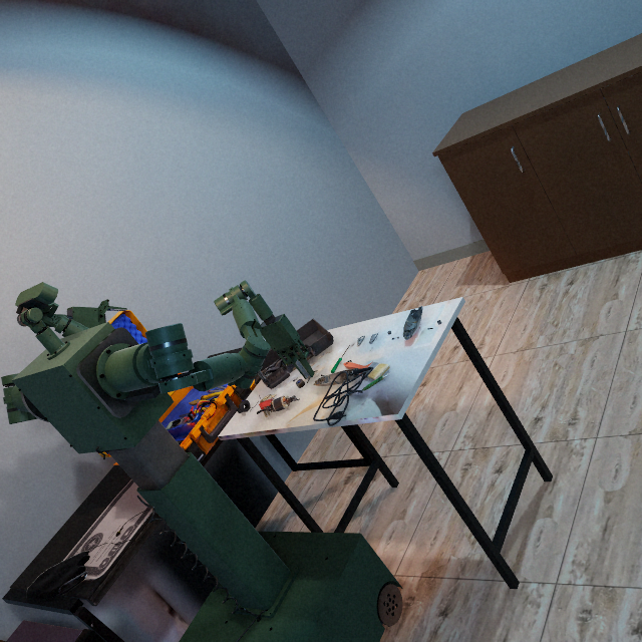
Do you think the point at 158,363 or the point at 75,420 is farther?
the point at 75,420

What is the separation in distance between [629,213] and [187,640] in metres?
2.51

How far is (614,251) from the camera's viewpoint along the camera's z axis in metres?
3.35

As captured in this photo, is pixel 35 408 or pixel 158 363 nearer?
pixel 158 363

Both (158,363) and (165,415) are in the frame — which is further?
(165,415)

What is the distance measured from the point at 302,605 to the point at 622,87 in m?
2.30

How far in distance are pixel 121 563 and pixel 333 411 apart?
788 millimetres

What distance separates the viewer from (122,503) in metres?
2.42

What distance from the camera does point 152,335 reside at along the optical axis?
163.5cm

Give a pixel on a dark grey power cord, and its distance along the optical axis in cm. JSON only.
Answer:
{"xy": [335, 415], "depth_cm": 196.8}

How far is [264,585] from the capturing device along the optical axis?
2167 mm

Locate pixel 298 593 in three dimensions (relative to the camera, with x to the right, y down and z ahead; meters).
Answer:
(-0.069, 0.828, 2.175)

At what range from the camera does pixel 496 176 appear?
3.36 m

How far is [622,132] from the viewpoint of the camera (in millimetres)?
2974

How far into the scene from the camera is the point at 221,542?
2.08 metres

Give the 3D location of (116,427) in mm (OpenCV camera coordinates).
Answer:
(-523, 274, 1831)

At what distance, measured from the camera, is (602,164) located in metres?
3.10

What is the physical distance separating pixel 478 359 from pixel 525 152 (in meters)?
1.39
